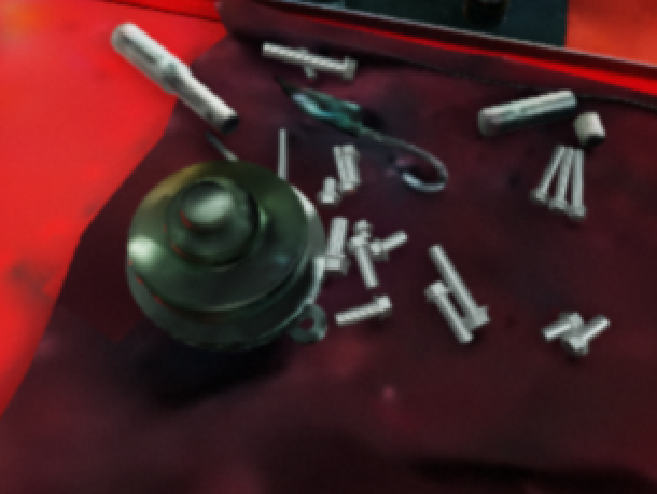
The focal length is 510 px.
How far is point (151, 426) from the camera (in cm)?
18.9
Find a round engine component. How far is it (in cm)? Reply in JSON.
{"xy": [218, 229], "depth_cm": 15.0}
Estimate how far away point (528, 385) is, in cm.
20.6
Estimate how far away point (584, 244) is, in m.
0.234
